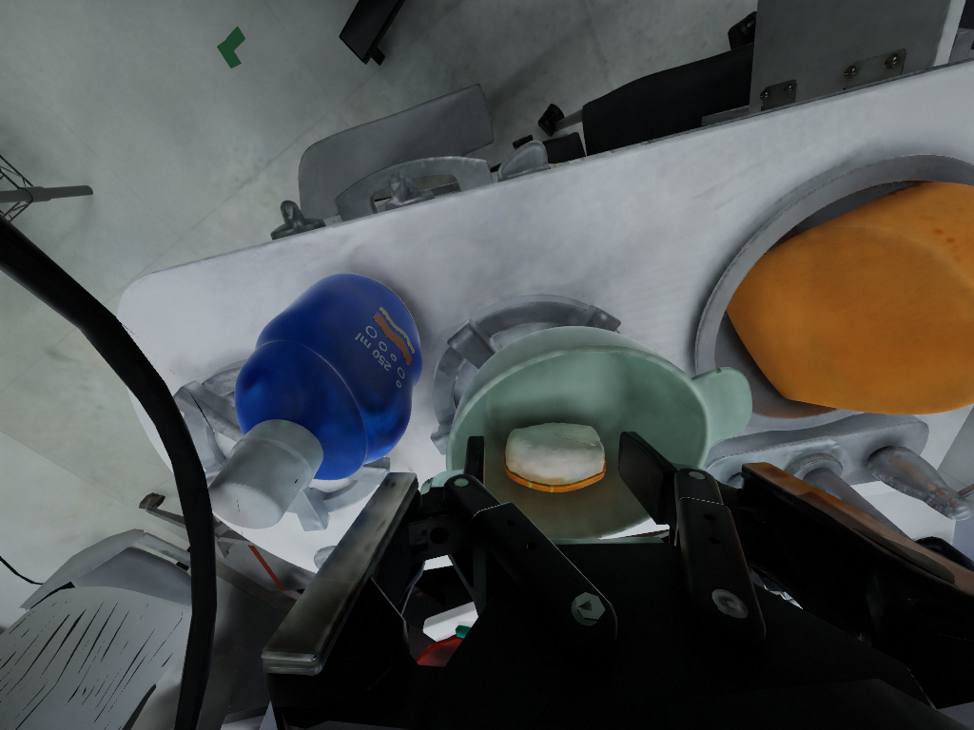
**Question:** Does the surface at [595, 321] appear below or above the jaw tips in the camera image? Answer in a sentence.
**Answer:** The surface at [595, 321] appears above the jaw tips in the camera image.

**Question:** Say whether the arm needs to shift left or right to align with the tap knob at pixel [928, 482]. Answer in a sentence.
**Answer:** In the photo, the tap knob at pixel [928, 482] is found to the right of the gripper.

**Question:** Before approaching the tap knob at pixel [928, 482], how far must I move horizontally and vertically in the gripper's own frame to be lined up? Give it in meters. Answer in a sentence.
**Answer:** In the tool frame, pointing the fingers straight at the tap knob at pixel [928, 482] calls for a shift of 0.253 metres to the right and 0.048 metres down.

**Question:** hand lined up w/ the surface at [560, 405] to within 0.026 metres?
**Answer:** yes

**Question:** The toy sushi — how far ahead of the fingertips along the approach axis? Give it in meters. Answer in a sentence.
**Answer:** The axial distance from the jaws to the toy sushi is 0.014 metres.

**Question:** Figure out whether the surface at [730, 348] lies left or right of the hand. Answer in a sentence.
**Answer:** With respect to the fingers, the surface at [730, 348] is located on the right.

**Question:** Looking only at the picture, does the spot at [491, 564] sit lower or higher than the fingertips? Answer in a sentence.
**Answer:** The spot at [491, 564] is lower in the picture.

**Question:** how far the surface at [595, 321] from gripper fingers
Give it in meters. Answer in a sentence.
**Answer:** The surface at [595, 321] is located 0.072 metres from the end effector's fingertips.

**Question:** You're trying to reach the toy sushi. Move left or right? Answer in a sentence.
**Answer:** With respect to the fingers, the toy sushi is located on the right.

